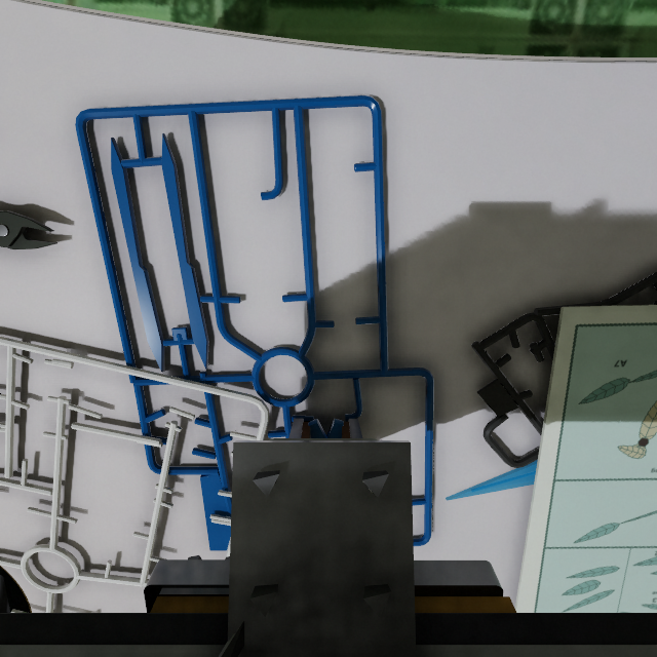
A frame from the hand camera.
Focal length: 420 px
Operator: is the blue runner at <179, 225> nearer to camera compared to pixel <504, 629>
Reply YES or NO.
Robot: NO.
Operator: What distance separates pixel <497, 267> from the camera (millimetres)?
Robot: 153 millimetres.
Operator: From the camera's point of view, is the white runner at <151, 375> more than 300 millimetres away? Reply YES or NO.
Robot: NO.
